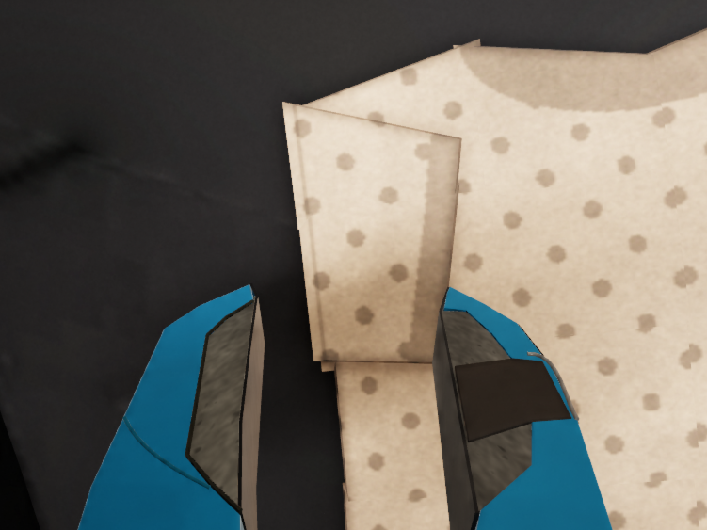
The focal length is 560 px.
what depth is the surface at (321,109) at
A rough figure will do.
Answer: 0.26 metres
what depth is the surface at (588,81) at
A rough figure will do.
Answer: 0.25 metres
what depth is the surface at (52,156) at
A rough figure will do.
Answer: 0.28 metres
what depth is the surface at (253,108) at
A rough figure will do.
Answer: 0.27 metres
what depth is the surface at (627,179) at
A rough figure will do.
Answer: 0.25 metres
